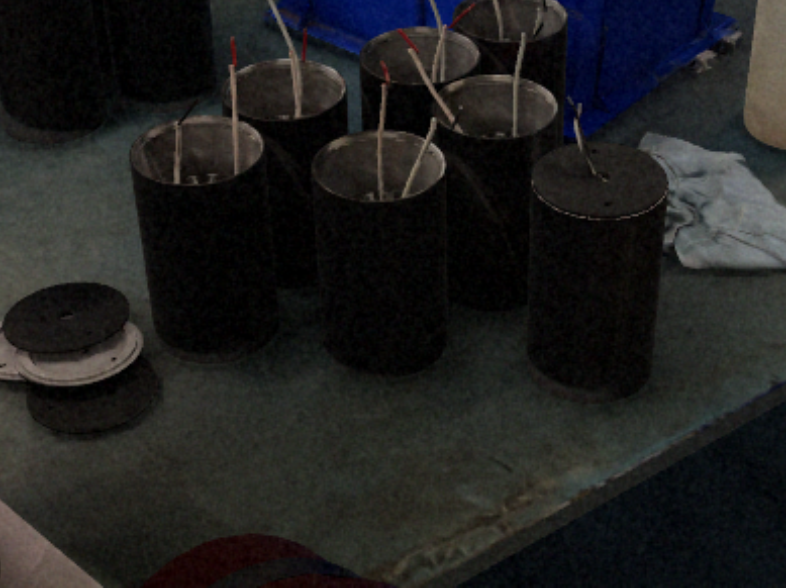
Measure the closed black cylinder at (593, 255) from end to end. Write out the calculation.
Physical span: about 19.0 cm
Opposite edges: (581, 402), (603, 141)
Apparent span = sqrt((603 - 581)^2 + (402 - 141)^2) = 262 px
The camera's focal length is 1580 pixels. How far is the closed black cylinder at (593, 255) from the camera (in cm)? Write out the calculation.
Distance from the camera = focal length * physical span / apparent span = 1580 * 19.0 / 262 = 114.6 cm
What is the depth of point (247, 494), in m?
1.070
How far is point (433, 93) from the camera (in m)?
1.172
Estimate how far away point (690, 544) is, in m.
2.147
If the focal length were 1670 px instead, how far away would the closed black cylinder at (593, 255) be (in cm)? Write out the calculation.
Distance from the camera = focal length * physical span / apparent span = 1670 * 19.0 / 262 = 121.1 cm
